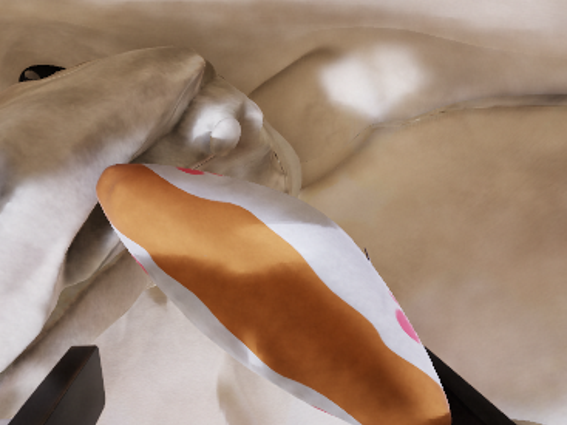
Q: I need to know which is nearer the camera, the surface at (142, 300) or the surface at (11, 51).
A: surface at (11, 51)
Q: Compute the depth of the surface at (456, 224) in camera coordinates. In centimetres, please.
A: 19.0
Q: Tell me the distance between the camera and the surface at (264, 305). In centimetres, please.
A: 7.4
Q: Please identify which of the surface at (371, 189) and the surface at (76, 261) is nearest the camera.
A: surface at (76, 261)
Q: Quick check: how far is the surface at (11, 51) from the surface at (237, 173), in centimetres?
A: 12.3
